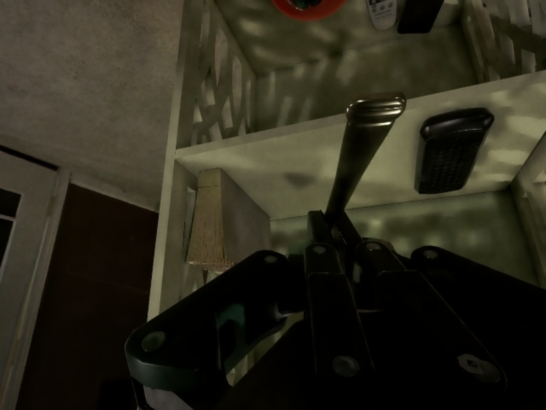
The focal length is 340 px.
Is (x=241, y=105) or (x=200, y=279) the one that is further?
(x=241, y=105)

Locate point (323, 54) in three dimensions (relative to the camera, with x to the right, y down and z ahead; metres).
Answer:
(0.094, -0.280, 0.639)

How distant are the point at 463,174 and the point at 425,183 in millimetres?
39

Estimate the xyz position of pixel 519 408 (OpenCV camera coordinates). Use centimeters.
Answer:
(4.8, 4.0, 6.7)

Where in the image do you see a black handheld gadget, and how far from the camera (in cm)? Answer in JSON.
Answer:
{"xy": [459, 146], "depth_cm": 31.6}

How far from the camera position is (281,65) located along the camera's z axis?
0.662 meters

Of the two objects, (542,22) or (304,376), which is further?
(542,22)

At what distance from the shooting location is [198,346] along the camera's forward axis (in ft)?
0.279

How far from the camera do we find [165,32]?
1145 millimetres

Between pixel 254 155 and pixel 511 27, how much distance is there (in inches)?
12.87

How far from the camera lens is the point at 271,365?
7.8cm

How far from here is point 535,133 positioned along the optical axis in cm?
33.5

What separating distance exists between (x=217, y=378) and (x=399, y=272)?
0.058m

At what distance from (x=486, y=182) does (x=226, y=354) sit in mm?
445

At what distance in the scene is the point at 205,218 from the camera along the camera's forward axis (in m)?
0.373

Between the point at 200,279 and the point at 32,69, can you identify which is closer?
the point at 200,279

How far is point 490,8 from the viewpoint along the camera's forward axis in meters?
0.442

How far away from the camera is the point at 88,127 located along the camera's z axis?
1625 millimetres
